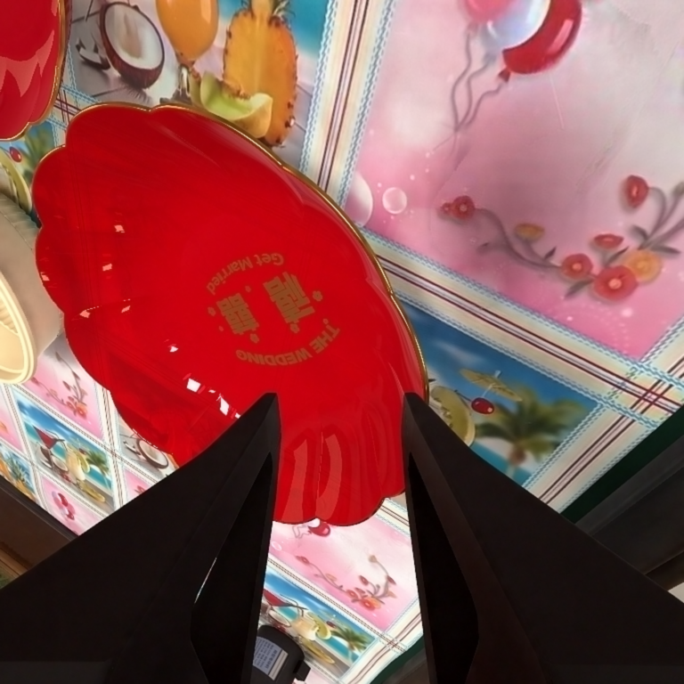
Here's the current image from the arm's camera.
Pixel [609, 566] is how far from pixel [535, 21], in centimetres? No need to be exact. Just the number.
14
Estimate depth: pixel [336, 48]. Report lengths in centimetres. No need to be exact. Just the number.
16
What's the as-the-crow-flies distance from pixel [336, 48] to pixel [526, 45], in centimetres? No need to be exact. Just the number.
6
Could you check which is nearer to the camera, pixel [407, 446] or pixel [640, 396]?
pixel [407, 446]
Which is the closer of the two, pixel [535, 21] or pixel [609, 566]?
pixel [609, 566]
Is pixel [526, 45] less than 30 cm from the camera?
yep
Pixel [579, 43] is less than 7.5 cm from camera, true?
nope
